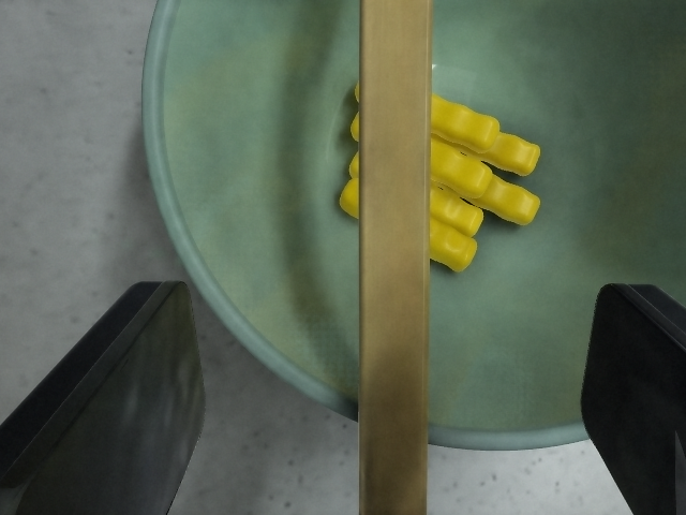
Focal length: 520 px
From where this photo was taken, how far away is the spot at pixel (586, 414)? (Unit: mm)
68 mm, roughly.
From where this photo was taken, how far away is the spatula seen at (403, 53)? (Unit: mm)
114 mm, roughly.
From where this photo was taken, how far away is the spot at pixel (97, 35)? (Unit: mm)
220 mm, roughly.
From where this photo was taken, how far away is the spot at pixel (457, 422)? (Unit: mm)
120 mm, roughly.
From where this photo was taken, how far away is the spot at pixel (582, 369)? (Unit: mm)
136 mm, roughly.
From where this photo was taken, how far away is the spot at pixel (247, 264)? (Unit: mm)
143 mm, roughly.
